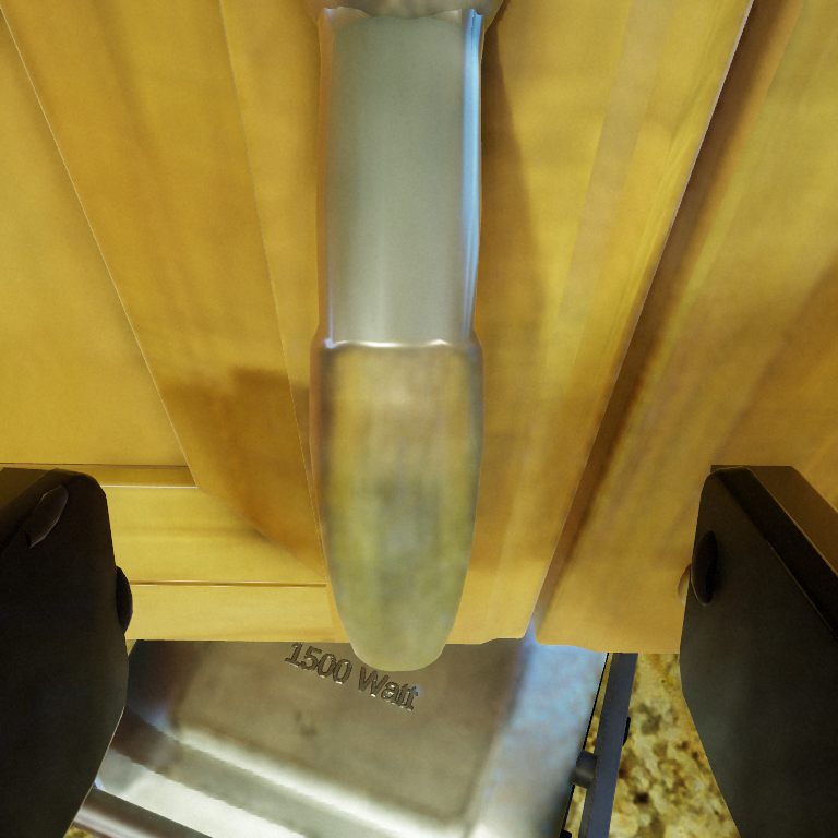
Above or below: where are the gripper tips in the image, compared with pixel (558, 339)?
below
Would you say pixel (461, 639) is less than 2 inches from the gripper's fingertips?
no
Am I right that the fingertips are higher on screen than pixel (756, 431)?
no
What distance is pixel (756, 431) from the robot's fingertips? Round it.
roughly 2 inches
